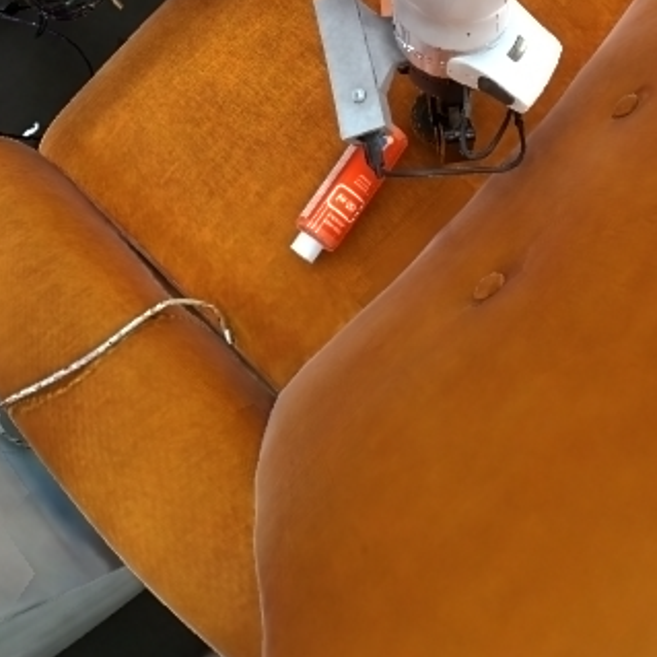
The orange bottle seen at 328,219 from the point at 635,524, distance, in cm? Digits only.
42.6

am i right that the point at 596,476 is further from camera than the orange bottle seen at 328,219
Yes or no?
No

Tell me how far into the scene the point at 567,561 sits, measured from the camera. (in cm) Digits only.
19.9

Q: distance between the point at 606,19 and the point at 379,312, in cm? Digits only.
48.5

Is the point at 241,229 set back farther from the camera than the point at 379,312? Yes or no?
Yes

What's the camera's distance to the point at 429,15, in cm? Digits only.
32.6

